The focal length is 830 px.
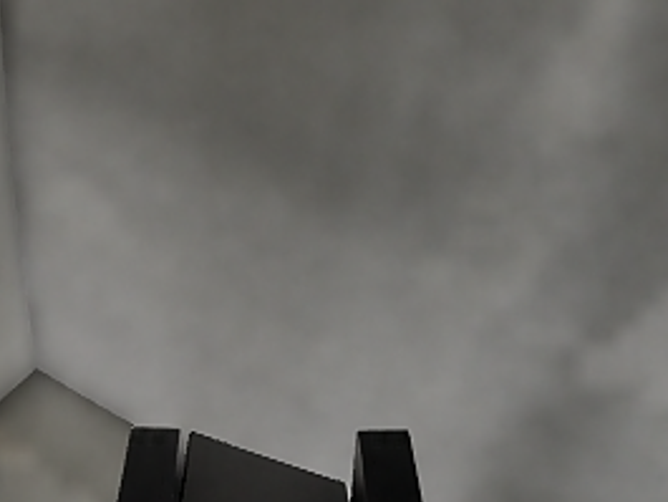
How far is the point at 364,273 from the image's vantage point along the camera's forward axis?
0.261 m

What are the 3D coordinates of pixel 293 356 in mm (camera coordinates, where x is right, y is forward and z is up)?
(-14, 296, -38)

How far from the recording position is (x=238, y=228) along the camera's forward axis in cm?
27.5

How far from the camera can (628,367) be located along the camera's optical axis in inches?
9.23

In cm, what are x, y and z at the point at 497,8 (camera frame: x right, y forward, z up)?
(4.1, 19.6, 5.9)

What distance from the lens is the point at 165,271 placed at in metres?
0.304

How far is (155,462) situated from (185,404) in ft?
0.818

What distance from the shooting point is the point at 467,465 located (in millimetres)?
286

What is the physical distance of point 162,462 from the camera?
10.0 cm

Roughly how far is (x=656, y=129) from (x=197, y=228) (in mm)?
158

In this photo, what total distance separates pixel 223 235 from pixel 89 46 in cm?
7.9

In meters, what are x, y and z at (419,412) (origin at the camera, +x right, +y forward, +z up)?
(0.030, 0.283, -0.056)

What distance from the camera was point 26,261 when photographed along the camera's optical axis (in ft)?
1.129

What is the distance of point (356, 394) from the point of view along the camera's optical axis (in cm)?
29.2

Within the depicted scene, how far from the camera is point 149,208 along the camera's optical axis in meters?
0.290
